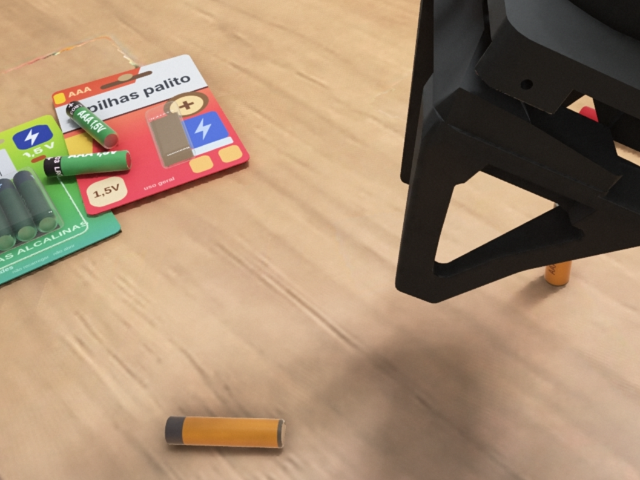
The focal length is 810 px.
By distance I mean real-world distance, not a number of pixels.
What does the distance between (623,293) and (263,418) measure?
0.156 meters

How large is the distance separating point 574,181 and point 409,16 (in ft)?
1.143

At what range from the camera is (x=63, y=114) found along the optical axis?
18.18 inches

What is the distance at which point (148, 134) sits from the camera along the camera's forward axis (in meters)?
0.440

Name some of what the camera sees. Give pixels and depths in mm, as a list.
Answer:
- orange battery (269, 437): 292 mm
- green battery (88, 162): 412 mm

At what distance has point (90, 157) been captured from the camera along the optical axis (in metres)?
0.413

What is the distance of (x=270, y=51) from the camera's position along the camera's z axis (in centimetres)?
49.7

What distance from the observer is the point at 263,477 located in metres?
0.291

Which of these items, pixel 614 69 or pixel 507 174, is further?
pixel 507 174

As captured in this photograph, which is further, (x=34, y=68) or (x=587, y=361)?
(x=34, y=68)

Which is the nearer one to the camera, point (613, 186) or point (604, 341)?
point (613, 186)

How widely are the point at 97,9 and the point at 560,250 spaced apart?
1.450 ft

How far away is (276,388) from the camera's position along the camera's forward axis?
12.49 inches

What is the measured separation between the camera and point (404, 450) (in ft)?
0.960

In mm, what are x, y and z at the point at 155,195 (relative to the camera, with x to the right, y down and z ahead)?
(-83, -22, 409)

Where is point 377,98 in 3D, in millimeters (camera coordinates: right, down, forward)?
(32, -79, 449)

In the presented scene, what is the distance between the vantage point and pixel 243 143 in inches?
17.02

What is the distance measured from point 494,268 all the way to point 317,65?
28.0 cm
